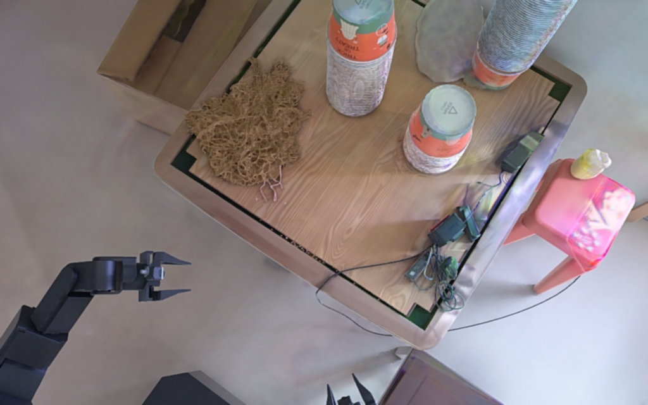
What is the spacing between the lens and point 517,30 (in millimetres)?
1379

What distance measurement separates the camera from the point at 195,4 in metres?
2.382

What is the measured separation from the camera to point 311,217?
1611 millimetres

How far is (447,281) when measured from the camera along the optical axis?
1566 mm

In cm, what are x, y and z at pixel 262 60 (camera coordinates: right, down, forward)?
(-17.9, -41.7, 172.5)

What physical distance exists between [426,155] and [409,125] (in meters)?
0.091

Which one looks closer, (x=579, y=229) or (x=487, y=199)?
(x=487, y=199)

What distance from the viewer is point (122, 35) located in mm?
2086

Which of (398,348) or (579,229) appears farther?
(398,348)

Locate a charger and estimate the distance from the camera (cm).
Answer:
(447,224), 153.7 cm

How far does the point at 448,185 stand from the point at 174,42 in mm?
1119

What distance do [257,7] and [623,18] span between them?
1226 mm

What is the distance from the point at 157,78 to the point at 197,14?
0.439 meters

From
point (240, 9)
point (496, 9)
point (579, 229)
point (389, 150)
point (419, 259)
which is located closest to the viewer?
point (496, 9)

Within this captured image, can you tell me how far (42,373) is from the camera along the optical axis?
1.239 metres

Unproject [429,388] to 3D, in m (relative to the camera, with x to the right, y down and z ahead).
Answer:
(0.326, 0.572, 1.811)

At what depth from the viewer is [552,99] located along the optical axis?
5.543 feet

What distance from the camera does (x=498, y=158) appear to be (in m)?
1.648
